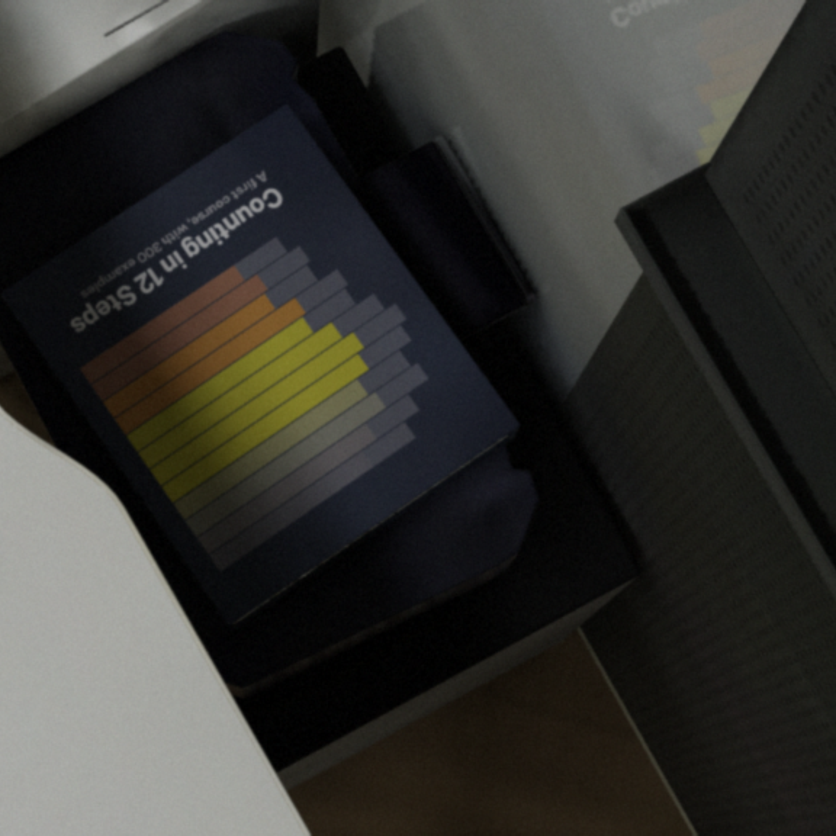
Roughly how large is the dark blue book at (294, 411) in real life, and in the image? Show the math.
Actual span ≈ 23.8 cm
Edges: (146, 196), (377, 531)
Span in the image = √((377 - 146)² + (531 - 196)²) = 407 px
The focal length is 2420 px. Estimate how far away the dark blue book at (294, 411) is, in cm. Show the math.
Depth = focal length × actual span / span in the image = 2420 × 23.8 / 407 = 141.5 cm
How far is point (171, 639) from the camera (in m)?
1.16
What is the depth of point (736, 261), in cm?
102.5
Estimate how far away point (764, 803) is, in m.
1.55
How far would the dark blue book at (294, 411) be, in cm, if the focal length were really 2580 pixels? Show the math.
Depth = focal length × actual span / span in the image = 2580 × 23.8 / 407 = 150.9 cm
